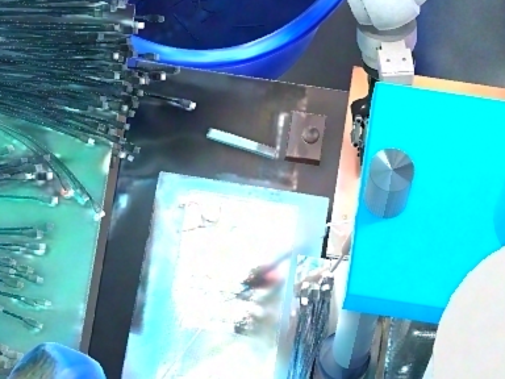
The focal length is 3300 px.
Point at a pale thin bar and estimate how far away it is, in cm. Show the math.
Position in the image: (249, 145)
Edge pixels: (207, 132), (274, 153)
Span in the image = √((274 − 207)² + (153 − 132)²) = 70 px
True span ≈ 9.5 cm
Depth = focal length × true span / span in the image = 3300 × 9.5 / 70 = 447.9 cm
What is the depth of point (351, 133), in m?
4.273
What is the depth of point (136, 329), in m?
4.283
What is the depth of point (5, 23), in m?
4.476
